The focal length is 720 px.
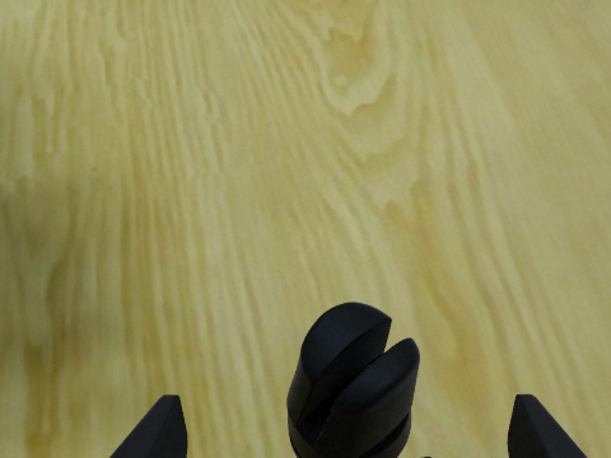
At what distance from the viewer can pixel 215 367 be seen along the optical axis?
328 mm

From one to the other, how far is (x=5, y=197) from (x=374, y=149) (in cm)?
20.0

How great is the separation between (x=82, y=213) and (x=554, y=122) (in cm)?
26.4

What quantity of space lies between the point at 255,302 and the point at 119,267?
72 mm

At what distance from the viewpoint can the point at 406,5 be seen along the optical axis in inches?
18.17

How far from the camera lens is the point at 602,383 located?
12.31 inches

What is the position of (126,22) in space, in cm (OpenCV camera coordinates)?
(-11.4, -13.2, 46.5)

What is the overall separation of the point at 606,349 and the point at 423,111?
0.167m

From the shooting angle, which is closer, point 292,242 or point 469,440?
point 469,440

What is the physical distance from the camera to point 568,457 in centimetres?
10.9

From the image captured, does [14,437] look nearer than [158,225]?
Yes

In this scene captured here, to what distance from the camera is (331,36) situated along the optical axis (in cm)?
44.9

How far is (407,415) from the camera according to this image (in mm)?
130

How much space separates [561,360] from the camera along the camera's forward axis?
320 millimetres

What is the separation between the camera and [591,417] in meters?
0.305

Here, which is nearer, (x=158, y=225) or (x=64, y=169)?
(x=158, y=225)

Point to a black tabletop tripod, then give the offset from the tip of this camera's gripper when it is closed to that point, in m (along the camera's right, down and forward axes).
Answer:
[340,367], offset (-0.002, -0.012, -0.016)

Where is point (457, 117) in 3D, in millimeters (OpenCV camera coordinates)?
(87, -64, 405)
